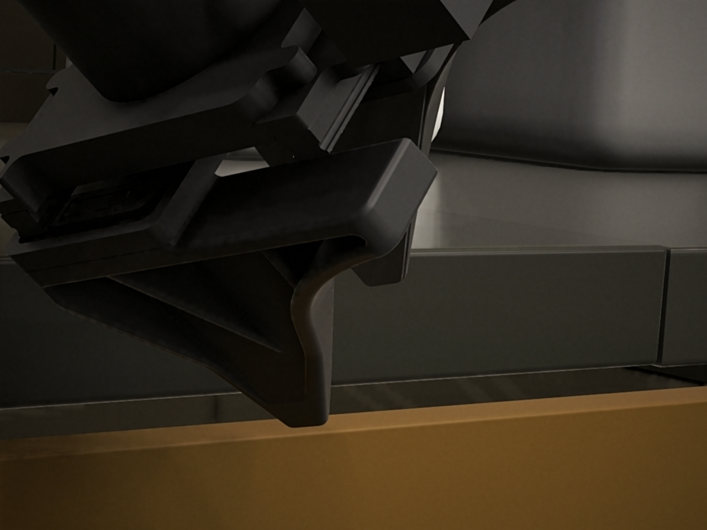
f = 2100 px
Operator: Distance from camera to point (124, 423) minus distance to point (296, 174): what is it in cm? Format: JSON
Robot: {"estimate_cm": 67.3}
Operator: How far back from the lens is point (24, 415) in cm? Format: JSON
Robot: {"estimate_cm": 102.6}
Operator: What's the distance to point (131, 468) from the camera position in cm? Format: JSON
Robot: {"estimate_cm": 50.0}
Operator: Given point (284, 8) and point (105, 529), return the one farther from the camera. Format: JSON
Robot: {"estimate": "point (105, 529)"}
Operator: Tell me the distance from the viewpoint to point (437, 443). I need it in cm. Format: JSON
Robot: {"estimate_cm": 56.1}
